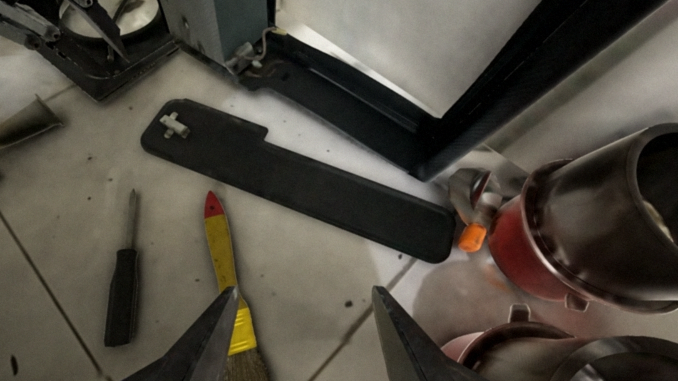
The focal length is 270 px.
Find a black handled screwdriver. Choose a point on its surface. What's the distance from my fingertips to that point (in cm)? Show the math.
Where the fingertips would meet: pixel (305, 291), depth ≈ 8.2 cm
Black handled screwdriver: pixel (126, 274), depth ≈ 22.6 cm
Forward = object depth − fingertip depth = 22.6 − 8.2 = 14.4 cm
Right of the fingertips ≈ -15.3 cm
Down from the fingertips ≈ 2.6 cm
Total distance = √(forward² + right² + down²) = √(14.4² + (-15.3)² + 2.6²) = 21.2 cm
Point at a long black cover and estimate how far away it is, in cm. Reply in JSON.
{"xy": [263, 172], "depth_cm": 27.3}
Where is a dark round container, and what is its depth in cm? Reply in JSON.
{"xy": [615, 216], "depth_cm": 16.2}
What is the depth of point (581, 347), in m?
0.125
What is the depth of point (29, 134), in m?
0.271
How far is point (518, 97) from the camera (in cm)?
17.5
